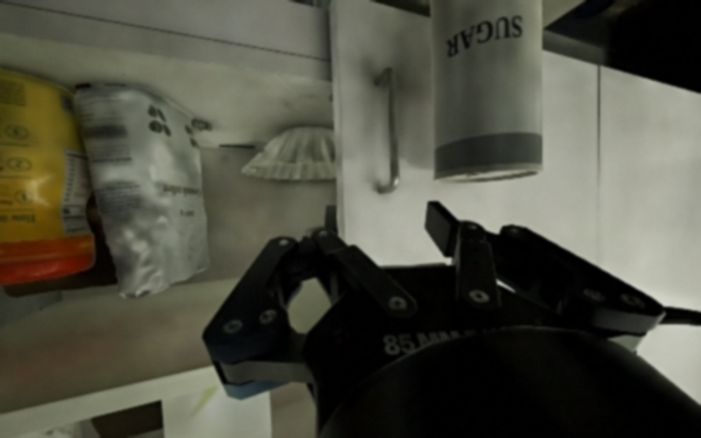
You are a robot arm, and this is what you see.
Which is the far one, the white coffee filters at (312, 143) or the sugar container at (501, 39)? Tell me briefly.
=> The white coffee filters sit farther back.
What's the z-distance of the coffee bag at (144, 164) from the camera? Tell me briefly.
=> Somewhere near 9.0 inches.
Compare pixel (125, 400) with pixel (641, 103): which one is closer to the camera? Tell me briefly.
=> Pixel (125, 400) sits closer.
Tell me the distance from the camera to pixel (30, 84). Tell me briefly.
=> Approximately 8.0 inches.
